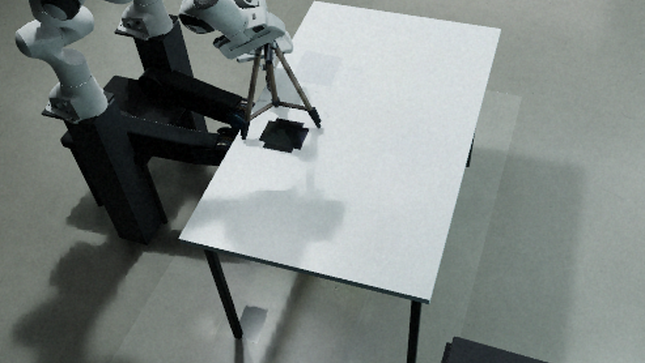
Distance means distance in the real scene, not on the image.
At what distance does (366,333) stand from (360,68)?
1026 millimetres

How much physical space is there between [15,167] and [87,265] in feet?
2.529

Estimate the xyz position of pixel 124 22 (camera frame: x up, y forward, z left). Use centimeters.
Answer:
(64.1, 276.8, 79.6)

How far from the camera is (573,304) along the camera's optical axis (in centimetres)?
267.8

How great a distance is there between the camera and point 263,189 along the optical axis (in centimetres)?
218.7

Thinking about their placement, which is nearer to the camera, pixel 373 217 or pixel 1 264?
pixel 373 217

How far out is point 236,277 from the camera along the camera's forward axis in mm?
2858

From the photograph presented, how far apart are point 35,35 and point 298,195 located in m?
0.971

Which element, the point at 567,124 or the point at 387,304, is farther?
the point at 567,124

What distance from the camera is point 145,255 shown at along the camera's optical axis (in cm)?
296.2

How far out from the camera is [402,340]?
103.23 inches

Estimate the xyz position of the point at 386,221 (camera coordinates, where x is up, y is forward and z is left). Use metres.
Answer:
(-0.122, 2.075, -0.196)

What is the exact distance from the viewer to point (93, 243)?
3.021 m

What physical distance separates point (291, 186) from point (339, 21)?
2.915 feet

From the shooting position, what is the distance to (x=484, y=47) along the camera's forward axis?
2598 millimetres

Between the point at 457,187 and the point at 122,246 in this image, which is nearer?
the point at 457,187

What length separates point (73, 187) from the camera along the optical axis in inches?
127.90
